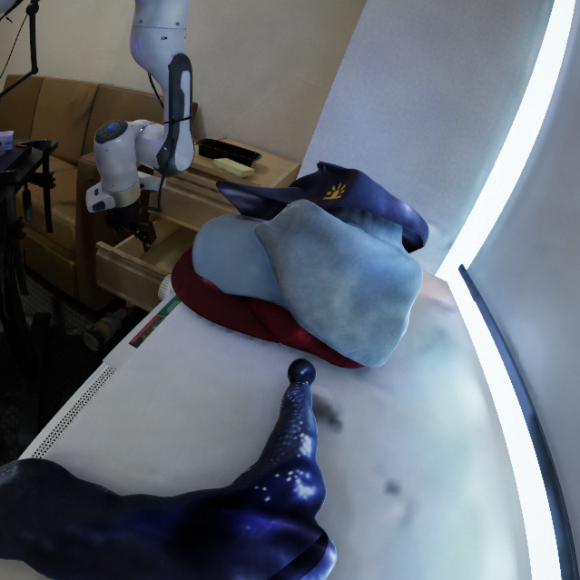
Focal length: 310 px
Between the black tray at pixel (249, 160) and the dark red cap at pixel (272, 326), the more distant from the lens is the black tray.
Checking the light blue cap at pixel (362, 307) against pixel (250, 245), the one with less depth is the light blue cap at pixel (362, 307).
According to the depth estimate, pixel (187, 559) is 10 cm from the camera.
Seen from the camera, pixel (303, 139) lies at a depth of 125 cm.
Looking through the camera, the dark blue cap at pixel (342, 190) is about 29 cm away.
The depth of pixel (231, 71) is 115 cm.
